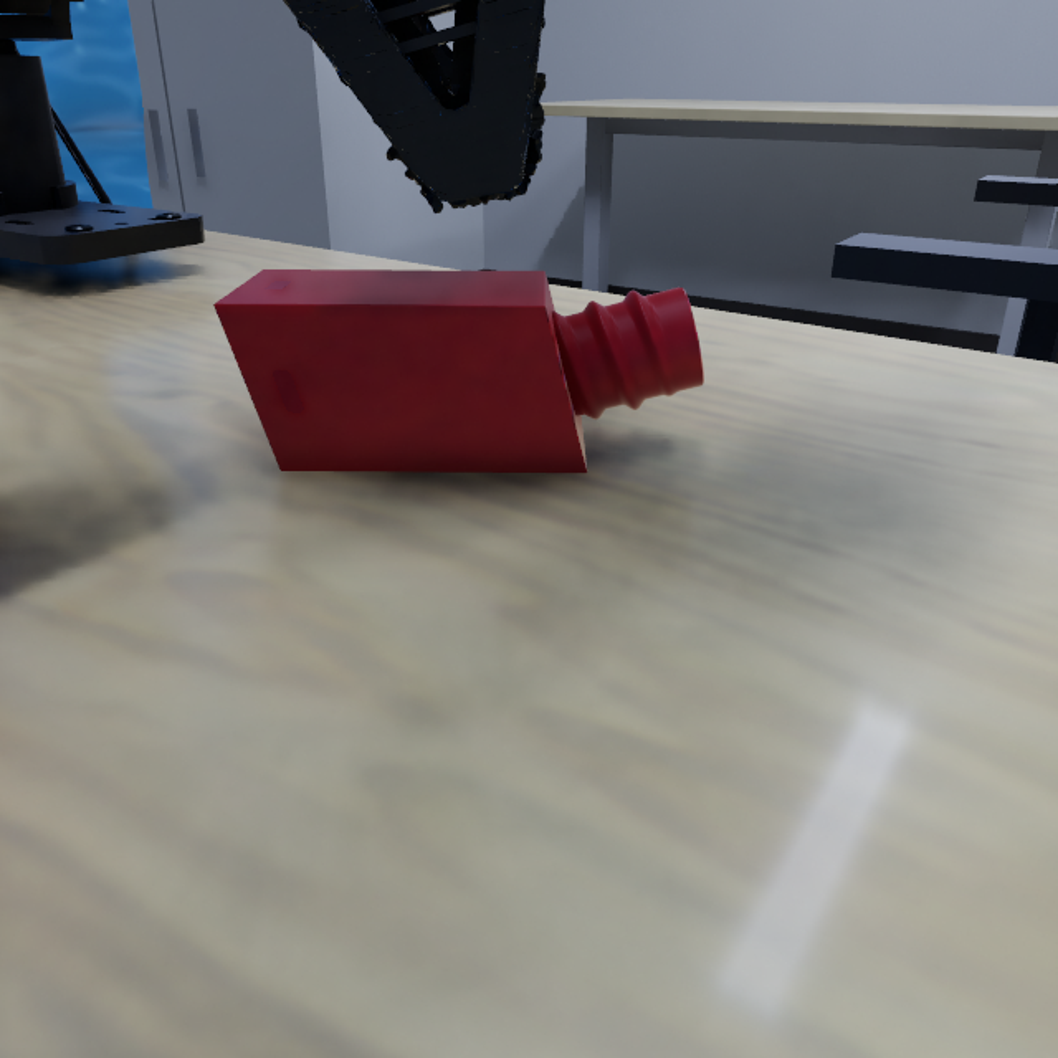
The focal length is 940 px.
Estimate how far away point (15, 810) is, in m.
0.104
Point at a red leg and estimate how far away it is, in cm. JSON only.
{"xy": [301, 336], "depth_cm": 18.0}
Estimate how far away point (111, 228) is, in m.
0.347
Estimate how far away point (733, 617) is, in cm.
14.1
